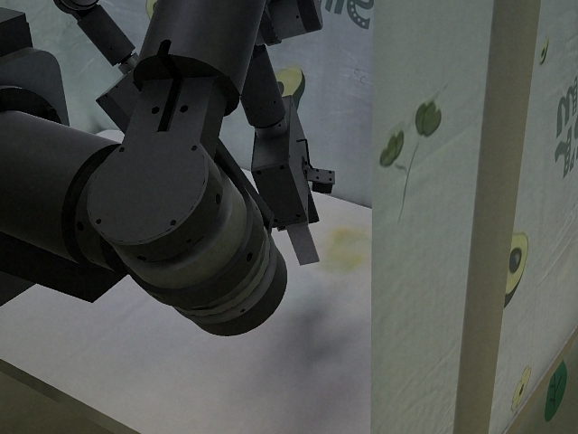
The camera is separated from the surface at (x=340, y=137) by 142.4 cm.
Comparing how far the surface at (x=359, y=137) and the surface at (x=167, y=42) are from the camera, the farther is the surface at (x=359, y=137).
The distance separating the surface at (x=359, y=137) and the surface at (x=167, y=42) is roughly 84.8 cm.
